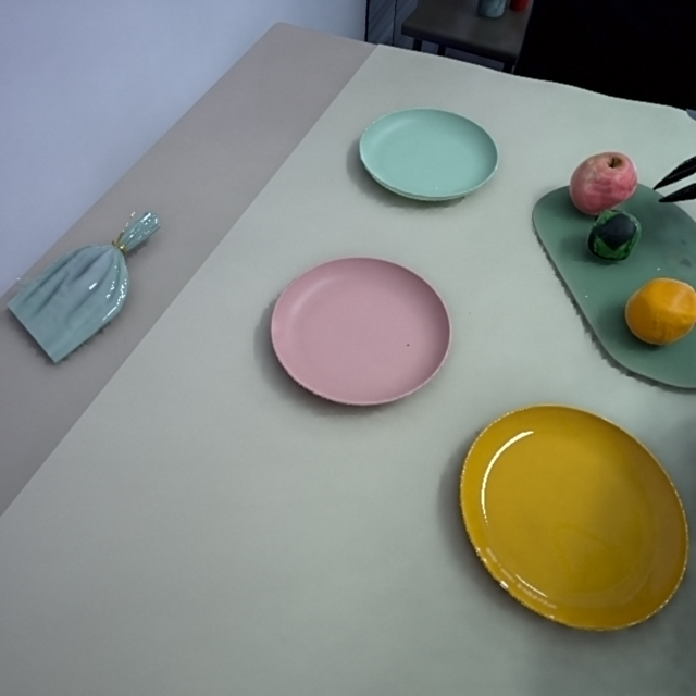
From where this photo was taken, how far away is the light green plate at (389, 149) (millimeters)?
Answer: 747 mm
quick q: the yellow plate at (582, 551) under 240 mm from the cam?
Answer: nope
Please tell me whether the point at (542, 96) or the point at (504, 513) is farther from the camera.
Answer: the point at (542, 96)
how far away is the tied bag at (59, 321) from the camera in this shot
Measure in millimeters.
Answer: 560 mm
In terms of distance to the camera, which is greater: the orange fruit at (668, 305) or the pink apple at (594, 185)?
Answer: the pink apple
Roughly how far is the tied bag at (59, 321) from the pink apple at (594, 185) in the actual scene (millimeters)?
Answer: 629 mm
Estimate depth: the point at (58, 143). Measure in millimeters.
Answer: 609 mm
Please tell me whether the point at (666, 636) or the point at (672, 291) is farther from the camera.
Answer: the point at (672, 291)
